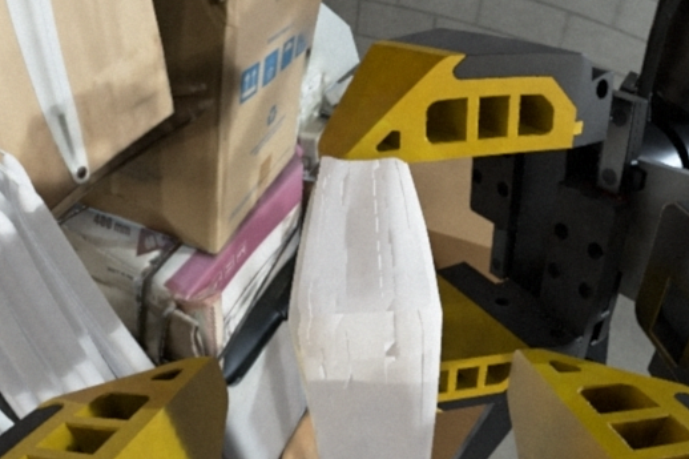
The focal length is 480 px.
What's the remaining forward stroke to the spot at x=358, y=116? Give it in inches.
1.7 in
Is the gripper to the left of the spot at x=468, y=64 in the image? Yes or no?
Yes
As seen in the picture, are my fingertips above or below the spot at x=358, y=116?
Below
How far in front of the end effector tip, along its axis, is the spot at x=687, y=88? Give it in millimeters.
101 mm
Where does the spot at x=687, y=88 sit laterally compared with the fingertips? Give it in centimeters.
12.9 cm to the right
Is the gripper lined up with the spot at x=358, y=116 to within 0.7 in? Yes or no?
No
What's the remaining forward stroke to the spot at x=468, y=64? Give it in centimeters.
3.9 cm
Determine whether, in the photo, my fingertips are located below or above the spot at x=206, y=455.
Above
